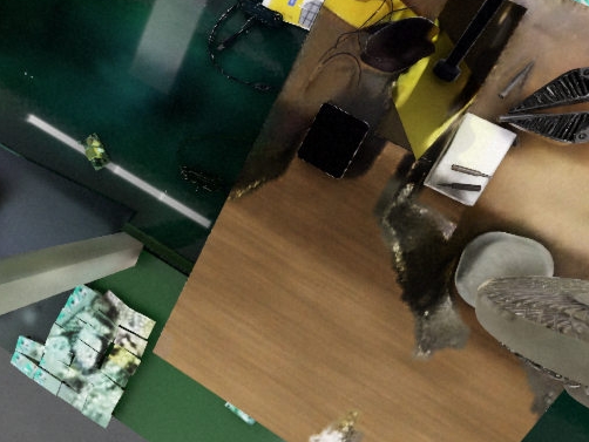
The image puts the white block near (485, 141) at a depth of 302 millimeters.
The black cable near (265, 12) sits 415 millimeters from the camera.
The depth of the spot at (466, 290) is 329 millimeters.
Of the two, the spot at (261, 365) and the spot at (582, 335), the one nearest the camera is the spot at (582, 335).
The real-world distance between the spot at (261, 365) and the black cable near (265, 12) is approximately 510 millimeters.
